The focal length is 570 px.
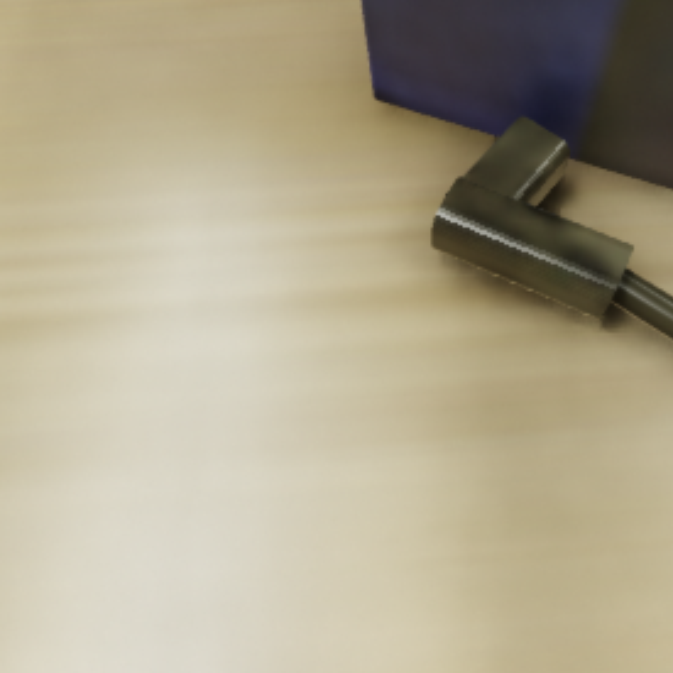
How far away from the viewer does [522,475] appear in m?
0.070

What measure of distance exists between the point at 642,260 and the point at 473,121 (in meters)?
0.035

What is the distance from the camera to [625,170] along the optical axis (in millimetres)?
83

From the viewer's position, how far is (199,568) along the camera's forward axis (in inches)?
2.89

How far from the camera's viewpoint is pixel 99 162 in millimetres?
103

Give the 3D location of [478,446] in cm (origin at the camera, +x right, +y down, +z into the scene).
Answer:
(2.0, 1.4, 7.3)

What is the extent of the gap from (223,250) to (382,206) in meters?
0.026

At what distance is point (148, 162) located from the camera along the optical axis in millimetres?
102

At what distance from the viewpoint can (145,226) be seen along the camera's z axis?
0.096 m

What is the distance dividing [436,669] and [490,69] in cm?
7.9

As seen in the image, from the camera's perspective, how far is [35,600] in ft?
0.248

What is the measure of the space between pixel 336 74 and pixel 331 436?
0.218 feet

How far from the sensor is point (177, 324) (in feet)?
0.288

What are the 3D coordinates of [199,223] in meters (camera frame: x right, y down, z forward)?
(-0.020, -0.018, 0.095)
